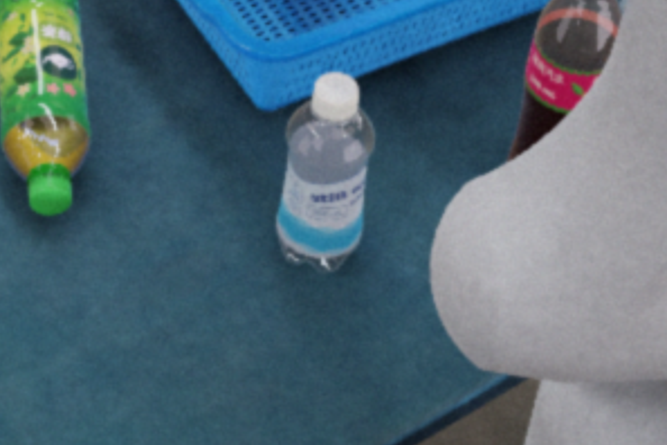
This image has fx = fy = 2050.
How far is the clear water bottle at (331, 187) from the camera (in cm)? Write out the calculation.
Actual span ≈ 5.4 cm
Opposite edges: (285, 181), (363, 192)
Span in the image = √((363 − 285)² + (192 − 181)²) = 79 px
Depth = focal length × actual span / span in the image = 2050 × 5.4 / 79 = 140.1 cm
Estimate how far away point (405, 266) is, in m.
1.471
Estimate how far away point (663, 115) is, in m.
0.919
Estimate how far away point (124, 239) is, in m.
1.480
